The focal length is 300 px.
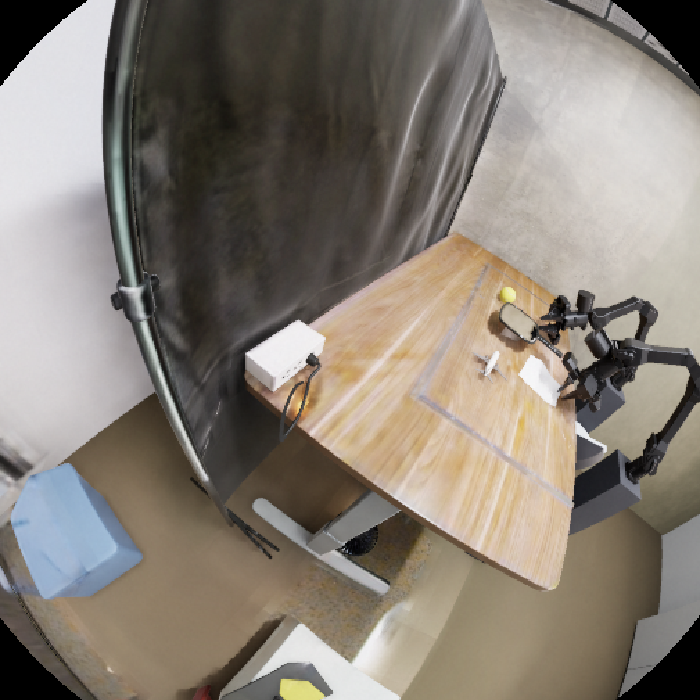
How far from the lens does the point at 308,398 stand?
520 millimetres

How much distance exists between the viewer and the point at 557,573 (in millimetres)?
368

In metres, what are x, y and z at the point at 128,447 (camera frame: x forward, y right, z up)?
(1.069, -1.011, -0.440)

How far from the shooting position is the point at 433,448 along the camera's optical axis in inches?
20.32

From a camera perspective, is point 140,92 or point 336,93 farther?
point 336,93

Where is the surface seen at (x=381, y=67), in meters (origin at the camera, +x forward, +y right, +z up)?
(0.286, 0.044, 0.390)

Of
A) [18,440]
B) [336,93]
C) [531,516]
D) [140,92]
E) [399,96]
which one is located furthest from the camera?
[18,440]

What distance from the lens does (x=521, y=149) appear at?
1112mm

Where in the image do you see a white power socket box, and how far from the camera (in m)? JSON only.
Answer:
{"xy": [289, 355], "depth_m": 0.513}

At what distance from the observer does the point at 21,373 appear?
0.581 metres

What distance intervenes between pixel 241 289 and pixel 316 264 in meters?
0.173

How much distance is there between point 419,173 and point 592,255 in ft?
3.882

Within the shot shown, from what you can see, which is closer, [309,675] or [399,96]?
[399,96]

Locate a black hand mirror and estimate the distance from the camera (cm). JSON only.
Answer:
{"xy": [519, 329], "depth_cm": 81.7}

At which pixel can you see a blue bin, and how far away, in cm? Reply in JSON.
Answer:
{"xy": [74, 539], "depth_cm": 51.7}

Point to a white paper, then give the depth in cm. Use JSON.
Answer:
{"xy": [545, 386], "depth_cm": 76.0}

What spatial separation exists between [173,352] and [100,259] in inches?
31.69

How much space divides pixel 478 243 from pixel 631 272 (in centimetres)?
89.5

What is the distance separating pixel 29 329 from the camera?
56.7 cm

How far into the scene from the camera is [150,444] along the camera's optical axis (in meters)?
1.123

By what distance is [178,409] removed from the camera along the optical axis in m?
0.308
